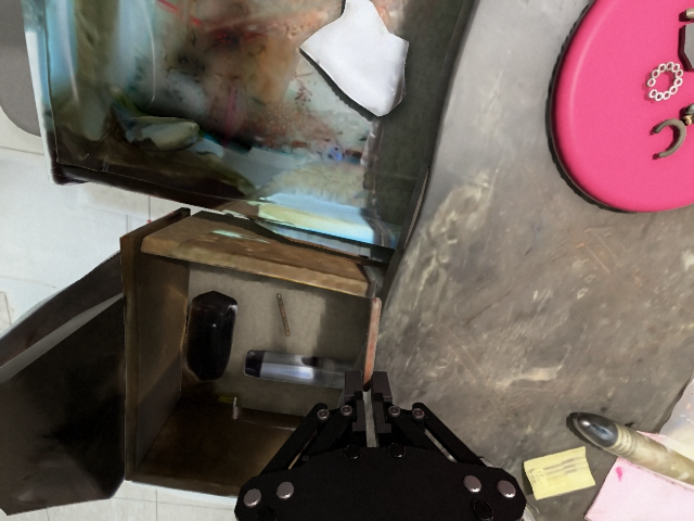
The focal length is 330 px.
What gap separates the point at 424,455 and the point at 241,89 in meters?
0.256

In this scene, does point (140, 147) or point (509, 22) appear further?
point (140, 147)

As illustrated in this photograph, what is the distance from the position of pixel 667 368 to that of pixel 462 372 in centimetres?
14.0

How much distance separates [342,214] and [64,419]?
1.099 ft

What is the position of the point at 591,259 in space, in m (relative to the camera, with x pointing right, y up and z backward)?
(0.146, 0.000, -0.199)

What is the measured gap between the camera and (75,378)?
13.49 inches

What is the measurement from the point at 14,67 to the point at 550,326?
81.5 centimetres

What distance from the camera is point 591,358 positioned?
223 millimetres

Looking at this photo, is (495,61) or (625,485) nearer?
(495,61)

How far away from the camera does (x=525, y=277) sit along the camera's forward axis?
20.2cm

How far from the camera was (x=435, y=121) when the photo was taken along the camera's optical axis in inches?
7.04

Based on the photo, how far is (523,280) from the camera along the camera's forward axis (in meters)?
0.203

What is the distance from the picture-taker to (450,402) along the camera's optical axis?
9.23 inches

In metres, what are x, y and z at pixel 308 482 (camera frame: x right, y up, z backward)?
(-0.013, -0.073, -0.110)

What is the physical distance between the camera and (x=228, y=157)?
0.797 ft

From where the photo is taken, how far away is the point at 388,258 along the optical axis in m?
0.246

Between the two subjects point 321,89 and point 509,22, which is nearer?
point 509,22
